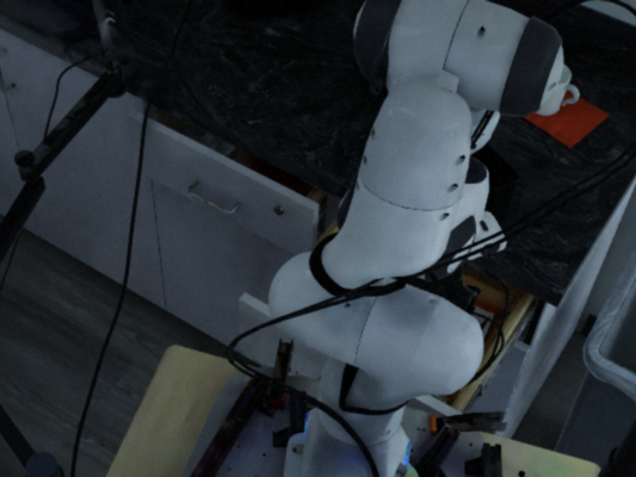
Query: How far away does the spot at (260, 339) sit from the point where this was shot?
A: 1.81m
B: 3.66m
C: 7.40m
Result: A
Query: Give me the range from the camera to the spot at (354, 371).
A: 0.81m
B: 1.25m
Result: B
Query: How far are the spot at (421, 48) and the spot at (628, 459) from each other?
A: 0.76m
B: 0.48m
Result: B
Query: 0.8m — is the spot at (459, 460) closer than that to the camera?
A: Yes
B: No
Result: B
